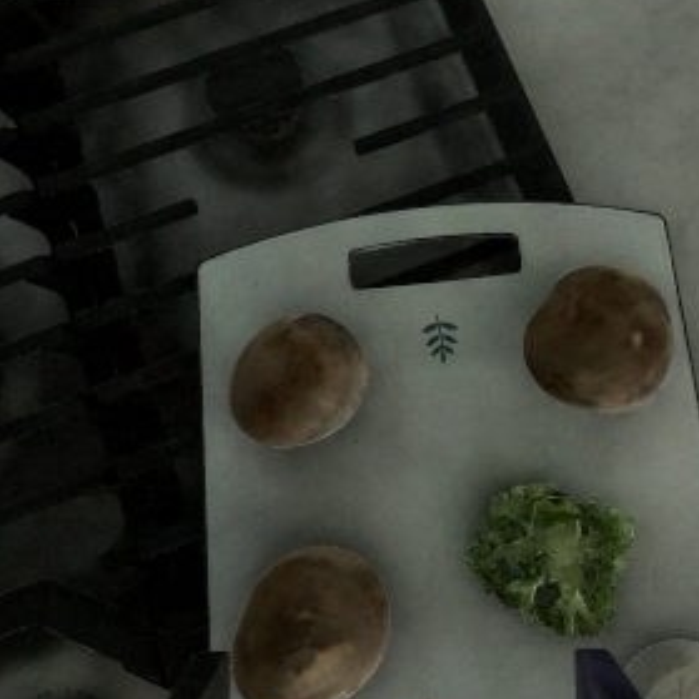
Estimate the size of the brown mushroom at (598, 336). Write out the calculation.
Physical size ≈ 5.5 cm
Edge pixels: (598, 263), (598, 413)
Apparent size = 413 − 263 = 150 px
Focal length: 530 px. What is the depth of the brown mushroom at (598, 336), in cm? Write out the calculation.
Distance from the camera = focal length × physical size / apparent size = 530 × 5.5 / 150 = 19.4 cm
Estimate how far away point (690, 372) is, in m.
0.231
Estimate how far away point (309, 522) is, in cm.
22.1
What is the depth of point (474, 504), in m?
0.222
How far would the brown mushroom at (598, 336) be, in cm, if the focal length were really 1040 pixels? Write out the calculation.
Distance from the camera = focal length × physical size / apparent size = 1040 × 5.5 / 150 = 38.1 cm
